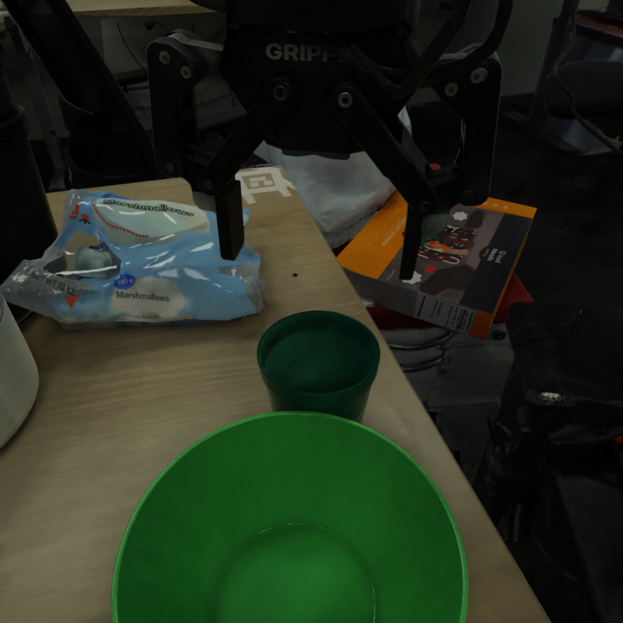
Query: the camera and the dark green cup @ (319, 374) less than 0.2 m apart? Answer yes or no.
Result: No.
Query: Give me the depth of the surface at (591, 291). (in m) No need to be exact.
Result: Approx. 1.72 m.
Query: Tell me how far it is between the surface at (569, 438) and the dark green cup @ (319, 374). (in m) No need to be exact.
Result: Approx. 0.20 m.
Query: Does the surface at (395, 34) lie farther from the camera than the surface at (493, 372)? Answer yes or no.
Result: No.
